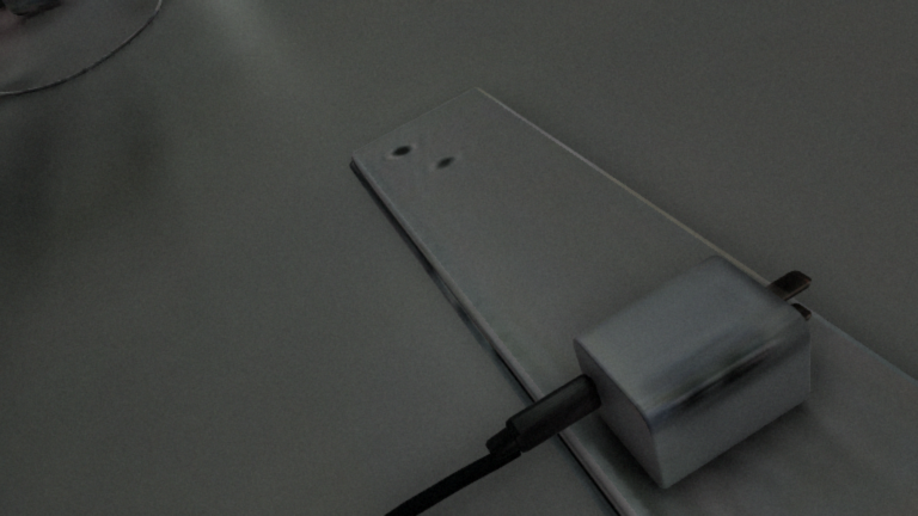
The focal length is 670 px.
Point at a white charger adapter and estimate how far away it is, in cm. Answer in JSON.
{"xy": [677, 394], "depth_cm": 15.3}
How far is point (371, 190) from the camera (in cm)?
34.3
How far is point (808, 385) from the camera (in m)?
0.170
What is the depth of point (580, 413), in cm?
17.9
